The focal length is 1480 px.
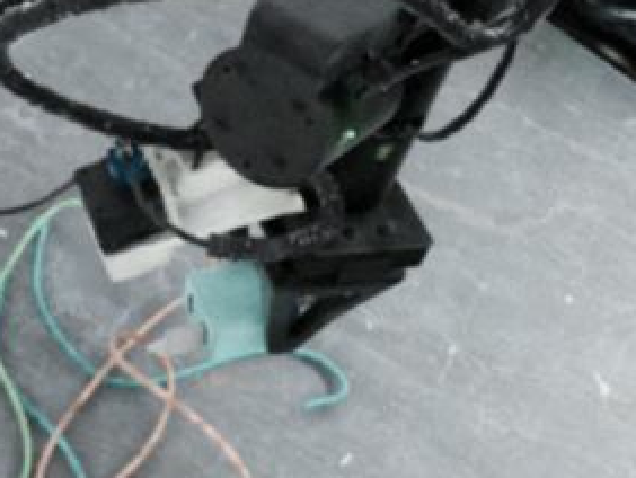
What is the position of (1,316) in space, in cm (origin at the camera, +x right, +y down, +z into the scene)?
(-17.4, 4.3, 82.2)

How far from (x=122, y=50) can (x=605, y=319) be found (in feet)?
1.11

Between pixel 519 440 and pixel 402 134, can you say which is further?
pixel 519 440

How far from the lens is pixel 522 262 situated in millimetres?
863

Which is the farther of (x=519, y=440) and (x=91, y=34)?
(x=91, y=34)

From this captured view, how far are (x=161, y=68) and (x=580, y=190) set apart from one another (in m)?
0.27

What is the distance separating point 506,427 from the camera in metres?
0.81

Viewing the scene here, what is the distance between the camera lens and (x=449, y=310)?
84.4 cm

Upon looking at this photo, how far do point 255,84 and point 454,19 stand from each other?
0.249 ft

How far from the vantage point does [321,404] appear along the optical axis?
31.25 inches

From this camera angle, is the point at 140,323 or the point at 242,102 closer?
the point at 242,102

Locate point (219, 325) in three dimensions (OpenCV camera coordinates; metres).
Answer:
(-0.046, 0.040, 0.696)

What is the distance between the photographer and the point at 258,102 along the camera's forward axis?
1.786 ft

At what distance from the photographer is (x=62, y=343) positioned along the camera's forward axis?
2.667 ft

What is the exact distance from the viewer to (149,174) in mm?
621

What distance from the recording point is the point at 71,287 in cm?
83.5

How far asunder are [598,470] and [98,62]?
0.39 meters

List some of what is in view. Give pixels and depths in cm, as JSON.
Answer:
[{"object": "teal plug", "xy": [213, 314], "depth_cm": 70.0}]
